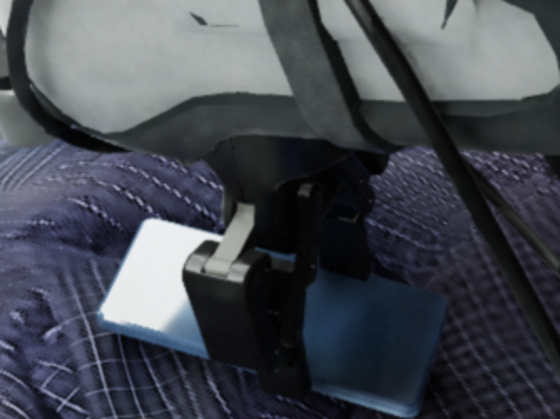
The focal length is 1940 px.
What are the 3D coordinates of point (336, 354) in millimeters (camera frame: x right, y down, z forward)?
(24, 61, 810)

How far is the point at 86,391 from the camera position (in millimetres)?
827

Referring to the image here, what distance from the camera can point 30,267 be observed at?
892 millimetres

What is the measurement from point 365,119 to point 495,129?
0.133ft

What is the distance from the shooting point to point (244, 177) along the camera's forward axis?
71.7 cm

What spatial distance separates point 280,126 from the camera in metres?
0.481

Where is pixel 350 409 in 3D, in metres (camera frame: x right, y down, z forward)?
(0.030, 0.085, 0.820)

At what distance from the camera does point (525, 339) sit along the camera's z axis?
0.865 meters

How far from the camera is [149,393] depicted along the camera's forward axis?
83.6 cm

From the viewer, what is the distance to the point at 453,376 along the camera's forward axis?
83.8cm

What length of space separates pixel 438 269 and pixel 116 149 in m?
0.335

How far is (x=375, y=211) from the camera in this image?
0.899m

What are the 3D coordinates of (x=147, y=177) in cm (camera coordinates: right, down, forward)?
(-6.1, -1.5, 90.5)

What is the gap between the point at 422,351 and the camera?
80.9 centimetres
